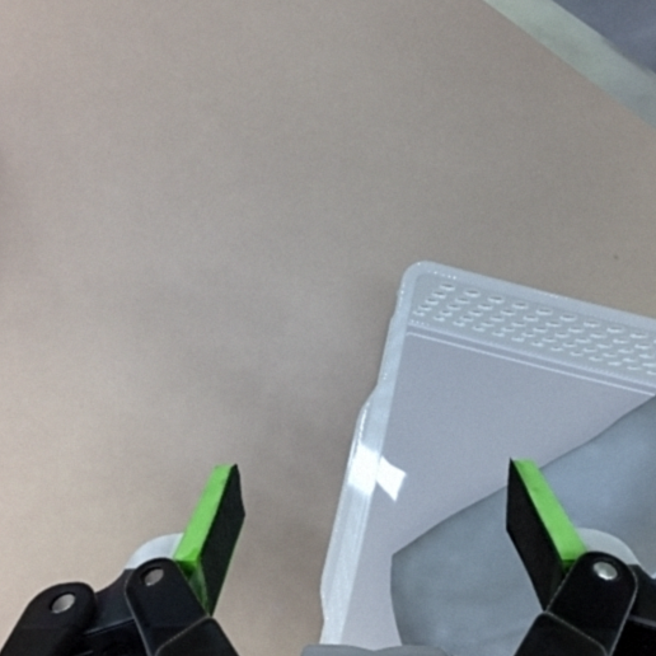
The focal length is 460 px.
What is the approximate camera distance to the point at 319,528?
0.816ft

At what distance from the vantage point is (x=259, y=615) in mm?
240

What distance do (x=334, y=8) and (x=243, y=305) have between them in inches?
8.09

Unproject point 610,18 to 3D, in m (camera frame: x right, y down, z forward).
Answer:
(0.870, -0.950, 1.389)

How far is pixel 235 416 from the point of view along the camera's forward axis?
0.837 feet

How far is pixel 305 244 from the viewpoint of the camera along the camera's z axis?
274 mm

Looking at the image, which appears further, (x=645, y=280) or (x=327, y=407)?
(x=645, y=280)

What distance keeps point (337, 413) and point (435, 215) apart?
0.446 feet

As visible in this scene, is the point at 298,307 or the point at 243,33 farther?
the point at 243,33

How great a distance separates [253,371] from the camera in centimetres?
26.0

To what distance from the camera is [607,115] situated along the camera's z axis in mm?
304

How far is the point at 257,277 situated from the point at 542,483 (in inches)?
7.45

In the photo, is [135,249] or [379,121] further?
[379,121]

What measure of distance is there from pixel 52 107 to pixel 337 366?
0.226 meters

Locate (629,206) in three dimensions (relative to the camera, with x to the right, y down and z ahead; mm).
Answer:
(198, -80, 294)

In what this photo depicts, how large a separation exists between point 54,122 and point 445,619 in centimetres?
32.9

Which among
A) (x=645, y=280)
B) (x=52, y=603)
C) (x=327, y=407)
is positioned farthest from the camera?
(x=645, y=280)

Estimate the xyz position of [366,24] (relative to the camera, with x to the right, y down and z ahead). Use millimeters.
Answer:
(26, -198, 301)

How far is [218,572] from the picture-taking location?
0.123m

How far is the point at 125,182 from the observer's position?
10.69 inches

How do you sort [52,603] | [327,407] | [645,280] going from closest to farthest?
[52,603] → [327,407] → [645,280]

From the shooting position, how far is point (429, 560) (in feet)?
0.711

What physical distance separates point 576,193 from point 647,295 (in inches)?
3.13
